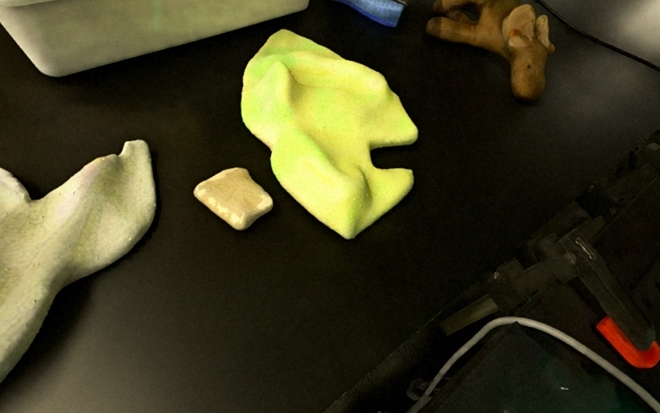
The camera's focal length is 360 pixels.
Pick the farther one: the brown plush animal near (520, 47) or the yellow-green cloth near (350, 118).
A. the yellow-green cloth
B. the brown plush animal
Answer: B
Need depth of the blue sponge near (368, 1) from the camera.
A. 506 mm
B. 1010 mm
Answer: A
Does pixel (90, 364) fall at a range of less than 600 mm from the camera?
A. Yes
B. No
Answer: A
